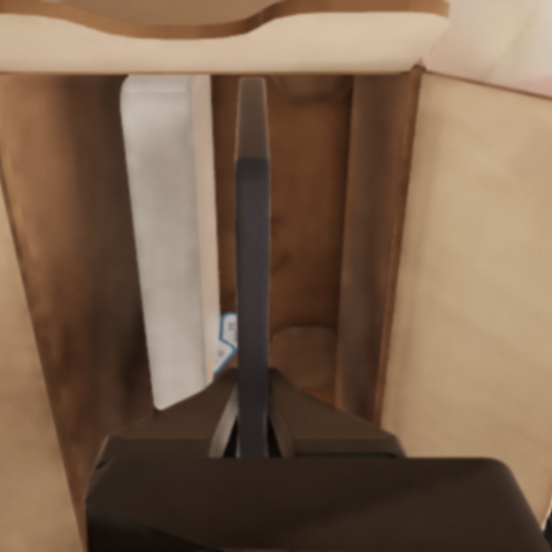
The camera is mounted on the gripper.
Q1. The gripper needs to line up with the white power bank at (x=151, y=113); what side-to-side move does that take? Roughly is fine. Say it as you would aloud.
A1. Three centimetres to the left.

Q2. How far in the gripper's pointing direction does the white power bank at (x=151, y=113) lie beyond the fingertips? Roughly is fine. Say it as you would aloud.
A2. Six centimetres.

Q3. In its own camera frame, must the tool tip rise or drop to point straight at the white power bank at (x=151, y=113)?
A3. Up.

